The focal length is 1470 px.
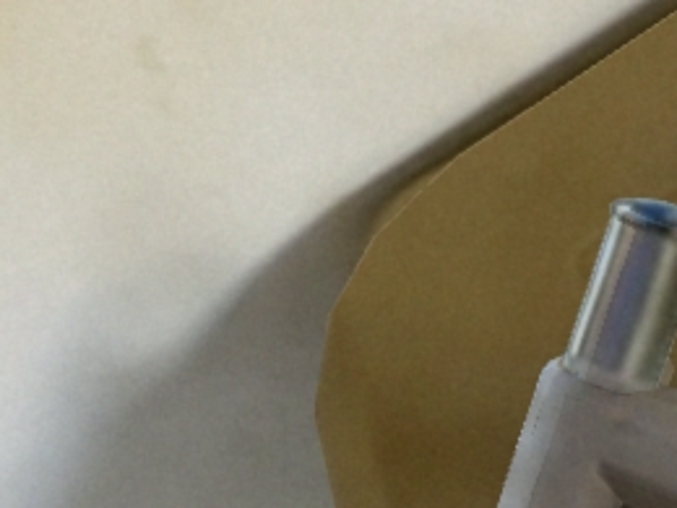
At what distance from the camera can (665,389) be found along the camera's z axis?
0.321 m

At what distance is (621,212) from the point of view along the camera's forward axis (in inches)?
12.21

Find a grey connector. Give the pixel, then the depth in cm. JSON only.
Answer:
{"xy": [579, 441], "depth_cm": 31.4}

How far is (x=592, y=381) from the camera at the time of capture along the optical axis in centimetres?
31.6

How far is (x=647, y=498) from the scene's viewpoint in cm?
31.5

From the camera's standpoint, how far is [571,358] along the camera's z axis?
0.321m

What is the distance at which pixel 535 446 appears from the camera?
32.1 cm
